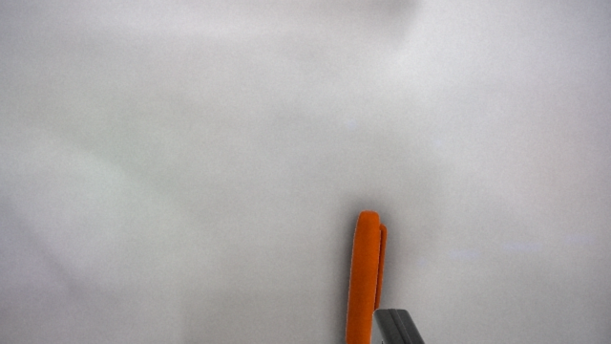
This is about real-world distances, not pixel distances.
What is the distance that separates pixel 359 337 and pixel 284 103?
4.45 inches

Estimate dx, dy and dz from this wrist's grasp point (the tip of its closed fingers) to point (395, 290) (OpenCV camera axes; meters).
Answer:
(0.016, 0.003, 0.078)

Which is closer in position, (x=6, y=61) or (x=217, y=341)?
(x=6, y=61)

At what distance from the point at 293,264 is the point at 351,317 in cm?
3.7

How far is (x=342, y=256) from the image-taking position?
0.785 ft

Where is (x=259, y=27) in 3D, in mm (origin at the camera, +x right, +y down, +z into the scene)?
(-20, -63, 220)

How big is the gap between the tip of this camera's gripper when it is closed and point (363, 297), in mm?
65

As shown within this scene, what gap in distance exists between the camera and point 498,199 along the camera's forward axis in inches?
9.18

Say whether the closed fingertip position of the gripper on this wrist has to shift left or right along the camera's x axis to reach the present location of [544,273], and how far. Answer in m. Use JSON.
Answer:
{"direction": "right", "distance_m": 0.087}

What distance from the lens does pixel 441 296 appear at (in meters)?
0.243

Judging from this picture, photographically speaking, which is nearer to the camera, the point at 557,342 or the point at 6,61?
the point at 6,61

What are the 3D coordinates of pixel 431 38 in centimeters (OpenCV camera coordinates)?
(5.5, -5.8, 22.0)

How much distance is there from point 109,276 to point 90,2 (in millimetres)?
126

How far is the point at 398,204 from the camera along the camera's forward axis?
9.22 inches

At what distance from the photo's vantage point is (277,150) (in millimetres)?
230

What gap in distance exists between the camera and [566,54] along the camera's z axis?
221 mm

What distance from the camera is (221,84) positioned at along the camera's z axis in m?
0.225

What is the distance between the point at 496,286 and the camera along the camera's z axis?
0.792 feet

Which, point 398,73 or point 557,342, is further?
point 557,342

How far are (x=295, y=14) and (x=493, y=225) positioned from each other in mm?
132

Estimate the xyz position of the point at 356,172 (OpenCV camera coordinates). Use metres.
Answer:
(0.023, 0.000, 0.232)

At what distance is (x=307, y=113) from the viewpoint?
0.227 meters

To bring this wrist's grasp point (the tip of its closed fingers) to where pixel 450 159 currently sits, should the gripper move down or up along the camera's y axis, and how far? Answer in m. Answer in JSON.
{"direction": "up", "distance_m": 0.060}

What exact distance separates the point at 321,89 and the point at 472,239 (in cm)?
10.0

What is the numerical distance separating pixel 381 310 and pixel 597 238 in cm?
13.7
